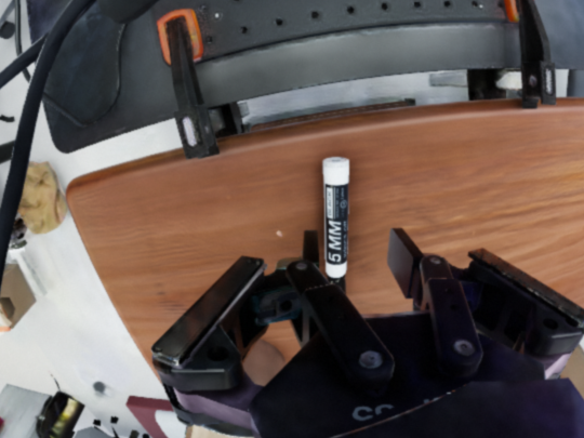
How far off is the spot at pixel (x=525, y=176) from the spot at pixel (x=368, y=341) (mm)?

245 mm.

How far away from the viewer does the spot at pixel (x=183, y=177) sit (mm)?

232 mm.

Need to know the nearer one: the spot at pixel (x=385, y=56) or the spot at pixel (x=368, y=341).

The spot at pixel (x=368, y=341).

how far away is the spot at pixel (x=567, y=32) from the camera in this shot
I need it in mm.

184 mm.

